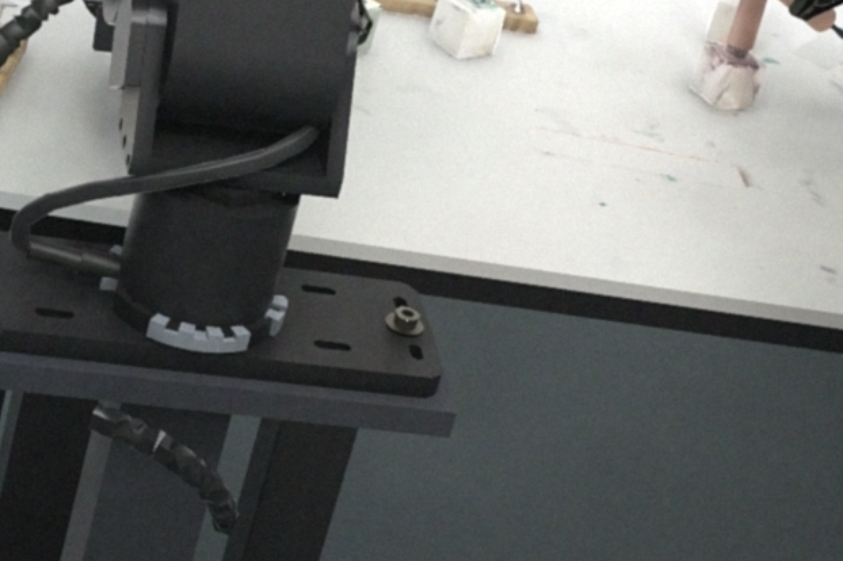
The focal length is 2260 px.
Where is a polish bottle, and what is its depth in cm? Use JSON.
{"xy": [729, 71], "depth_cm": 124.6}
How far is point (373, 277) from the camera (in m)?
1.029
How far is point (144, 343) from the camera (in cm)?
85.5
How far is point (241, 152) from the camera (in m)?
0.857
